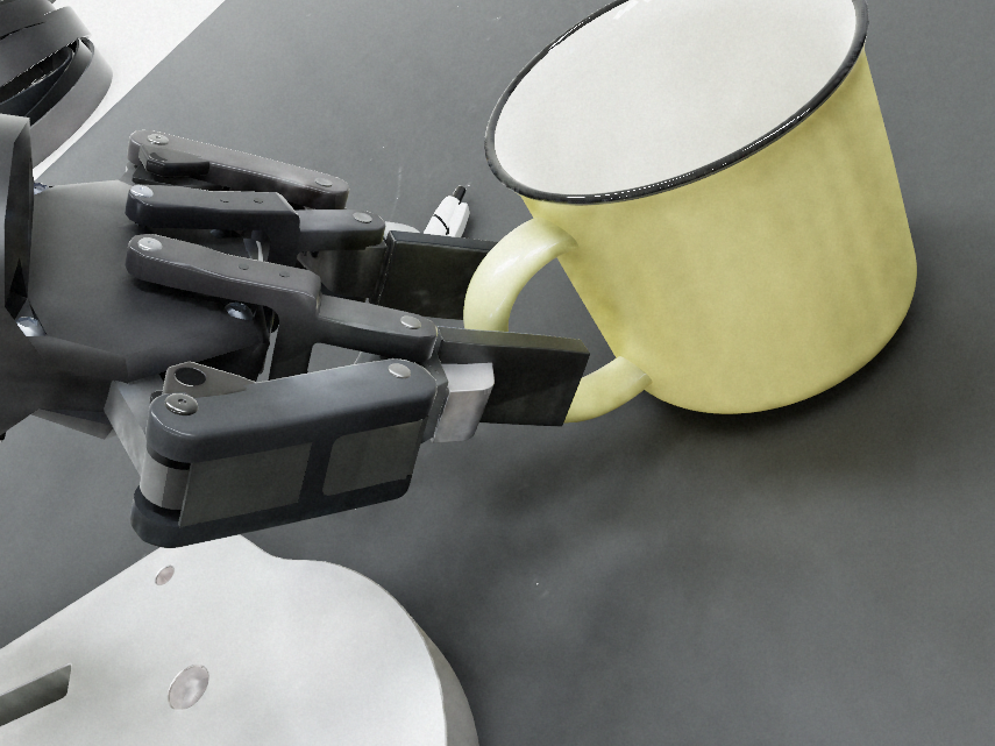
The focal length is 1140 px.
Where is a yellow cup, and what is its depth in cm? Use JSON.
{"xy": [717, 283], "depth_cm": 26.7}
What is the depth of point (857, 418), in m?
0.286
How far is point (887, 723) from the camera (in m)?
0.230
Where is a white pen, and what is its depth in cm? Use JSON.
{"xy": [456, 211], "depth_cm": 43.5}
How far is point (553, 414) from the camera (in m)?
0.267
